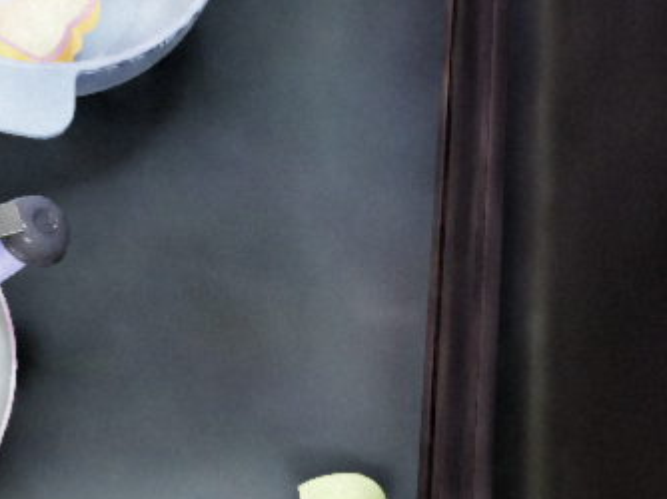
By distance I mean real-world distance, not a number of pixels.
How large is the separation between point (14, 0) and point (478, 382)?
19.4 centimetres

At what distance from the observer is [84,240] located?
0.322 metres

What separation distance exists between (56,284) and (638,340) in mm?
181

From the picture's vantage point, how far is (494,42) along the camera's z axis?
37.2cm

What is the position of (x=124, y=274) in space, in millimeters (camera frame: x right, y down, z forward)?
(-69, 8, 324)

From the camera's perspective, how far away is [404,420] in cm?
34.3

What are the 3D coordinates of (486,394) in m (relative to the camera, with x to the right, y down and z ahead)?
(0.053, 0.050, 0.335)

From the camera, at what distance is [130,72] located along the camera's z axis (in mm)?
299

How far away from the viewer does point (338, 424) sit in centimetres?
33.5

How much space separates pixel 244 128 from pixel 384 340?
0.091 metres

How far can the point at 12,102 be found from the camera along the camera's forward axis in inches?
10.65

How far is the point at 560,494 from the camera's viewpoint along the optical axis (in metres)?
0.299

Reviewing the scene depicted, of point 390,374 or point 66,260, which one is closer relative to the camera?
point 66,260

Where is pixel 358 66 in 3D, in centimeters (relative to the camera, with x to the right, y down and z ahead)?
(0.9, -7.0, 37.2)

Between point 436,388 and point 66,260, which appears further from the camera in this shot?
point 436,388

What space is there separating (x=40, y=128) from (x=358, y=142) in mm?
130

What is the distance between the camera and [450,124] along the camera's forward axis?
1.228 feet

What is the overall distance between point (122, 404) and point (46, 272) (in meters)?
0.049

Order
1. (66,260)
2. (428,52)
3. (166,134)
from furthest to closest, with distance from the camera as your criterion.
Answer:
(428,52) > (166,134) > (66,260)

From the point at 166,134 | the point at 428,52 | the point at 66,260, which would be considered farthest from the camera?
the point at 428,52

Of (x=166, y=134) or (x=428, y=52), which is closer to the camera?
(x=166, y=134)

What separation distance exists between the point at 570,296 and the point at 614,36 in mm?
85

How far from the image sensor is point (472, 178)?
0.354 m
